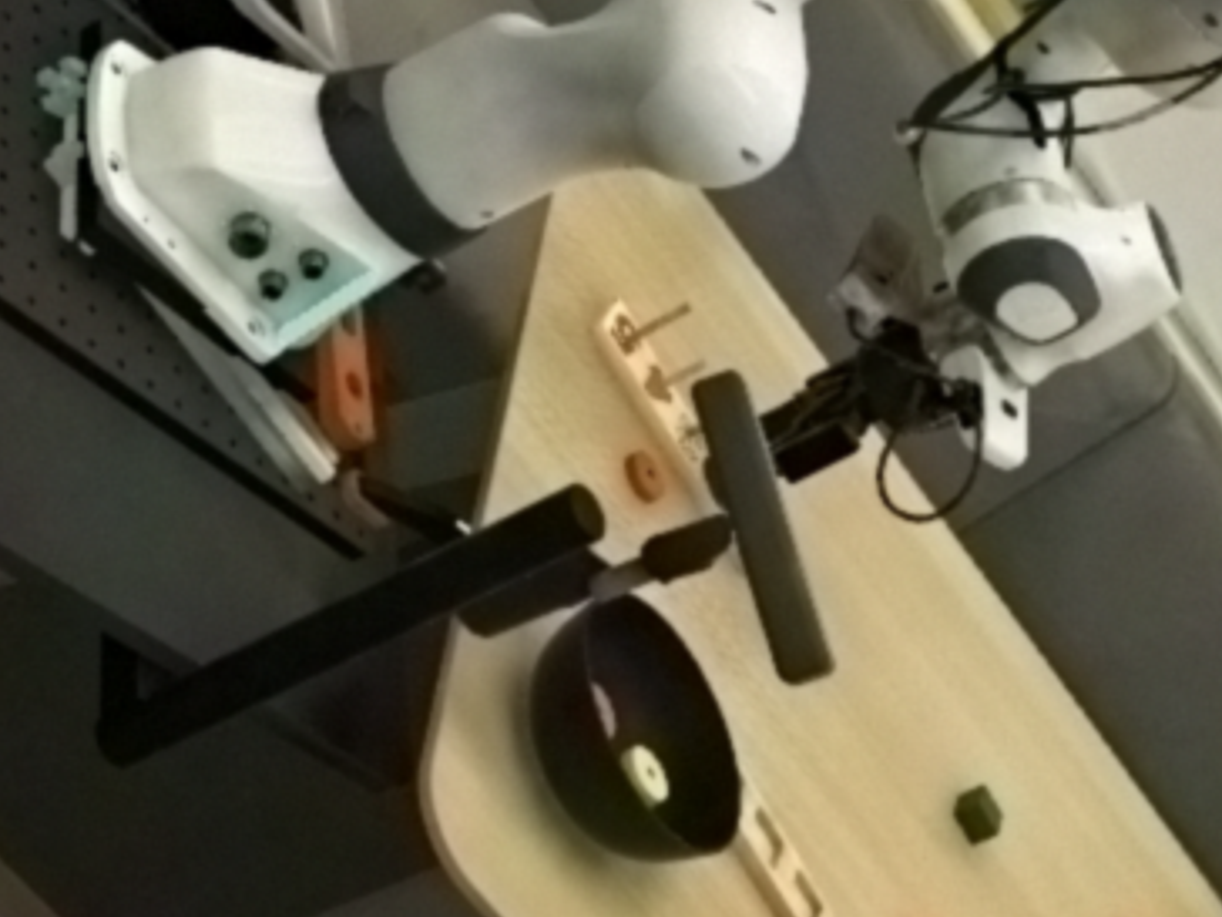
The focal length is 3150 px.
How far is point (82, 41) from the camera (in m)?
1.90
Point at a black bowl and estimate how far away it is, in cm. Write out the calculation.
Location: (622, 666)
Endpoints: (570, 618), (690, 859)
Span in pixels = sqrt((690 - 570)**2 + (859 - 618)**2) = 269 px
True span ~ 15.8 cm
Distance from the camera = focal length * true span / span in pixels = 3150 * 15.8 / 269 = 185.0 cm
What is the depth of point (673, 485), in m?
2.23
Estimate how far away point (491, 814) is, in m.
1.79
